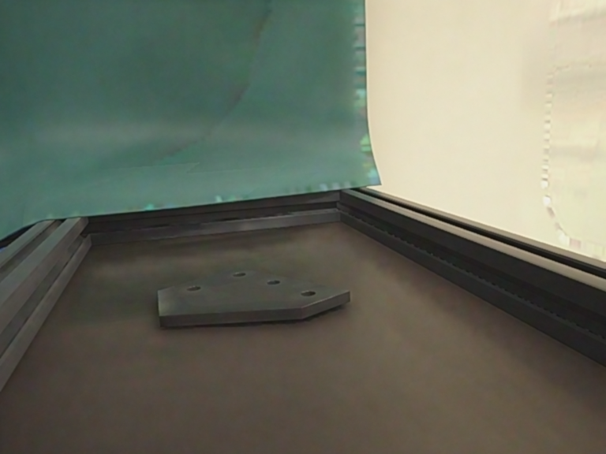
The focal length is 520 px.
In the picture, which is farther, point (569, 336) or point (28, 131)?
point (28, 131)

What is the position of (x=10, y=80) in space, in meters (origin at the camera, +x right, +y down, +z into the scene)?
(-0.157, -0.079, 0.280)

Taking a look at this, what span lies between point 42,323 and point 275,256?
108 mm

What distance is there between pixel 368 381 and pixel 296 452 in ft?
0.107

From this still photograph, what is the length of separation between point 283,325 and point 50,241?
0.356 feet

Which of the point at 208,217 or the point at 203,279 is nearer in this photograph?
the point at 203,279

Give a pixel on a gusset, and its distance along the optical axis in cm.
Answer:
(222, 306), 17.2 cm

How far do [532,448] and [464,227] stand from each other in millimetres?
122

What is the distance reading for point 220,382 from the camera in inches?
5.23

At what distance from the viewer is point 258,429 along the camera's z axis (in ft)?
0.368

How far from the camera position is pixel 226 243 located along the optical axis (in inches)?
11.14

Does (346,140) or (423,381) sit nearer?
(423,381)

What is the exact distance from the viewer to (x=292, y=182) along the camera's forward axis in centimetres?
30.5

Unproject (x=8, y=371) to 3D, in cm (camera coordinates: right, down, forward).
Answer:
(-7.8, 3.8, 13.7)

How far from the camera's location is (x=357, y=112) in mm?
333

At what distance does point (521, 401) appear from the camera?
118 millimetres

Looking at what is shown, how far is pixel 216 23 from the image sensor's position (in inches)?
11.86

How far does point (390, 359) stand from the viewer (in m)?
0.141
